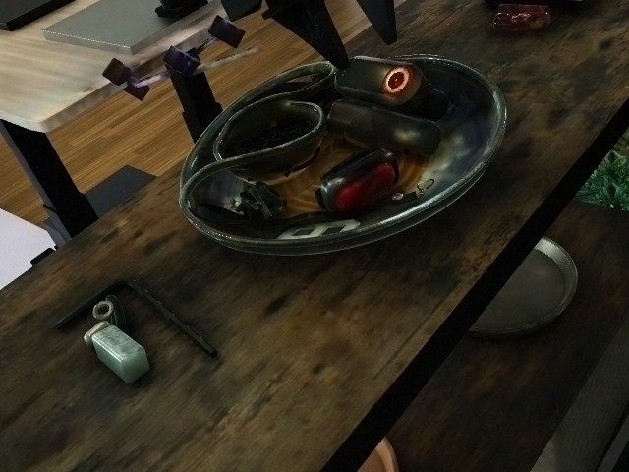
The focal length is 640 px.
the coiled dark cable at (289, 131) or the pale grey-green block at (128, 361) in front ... The pale grey-green block
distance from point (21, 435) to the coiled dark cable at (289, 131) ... 32.9 centimetres
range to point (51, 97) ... 91.0 centimetres
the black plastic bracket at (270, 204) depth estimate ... 51.7 centimetres
